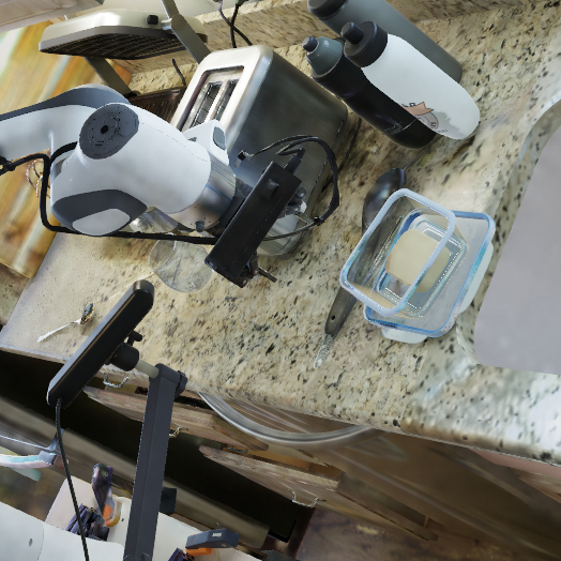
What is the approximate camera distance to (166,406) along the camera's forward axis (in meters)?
1.473

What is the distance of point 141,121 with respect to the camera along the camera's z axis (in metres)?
1.407

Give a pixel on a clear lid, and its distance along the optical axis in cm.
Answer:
[459,287], 164.8 cm

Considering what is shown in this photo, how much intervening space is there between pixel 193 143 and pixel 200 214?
0.080m

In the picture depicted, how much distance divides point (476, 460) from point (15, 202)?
118.6cm

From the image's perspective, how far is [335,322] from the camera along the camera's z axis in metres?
1.787

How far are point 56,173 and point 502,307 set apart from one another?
592mm

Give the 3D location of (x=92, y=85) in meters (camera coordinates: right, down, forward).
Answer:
(-0.219, -0.227, 1.529)

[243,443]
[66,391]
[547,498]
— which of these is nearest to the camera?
[66,391]

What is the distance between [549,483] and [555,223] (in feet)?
1.105

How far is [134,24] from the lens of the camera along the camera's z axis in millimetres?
2162

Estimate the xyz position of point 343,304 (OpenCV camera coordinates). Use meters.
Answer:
(0.085, 0.033, 1.790)

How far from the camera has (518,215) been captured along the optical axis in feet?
5.564

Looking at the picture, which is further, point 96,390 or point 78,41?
point 96,390

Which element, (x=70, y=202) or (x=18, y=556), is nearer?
(x=70, y=202)

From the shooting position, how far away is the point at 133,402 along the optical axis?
251.6cm

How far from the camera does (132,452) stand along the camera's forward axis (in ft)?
9.367

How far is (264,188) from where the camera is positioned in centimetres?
147.9

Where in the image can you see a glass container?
[377,290]
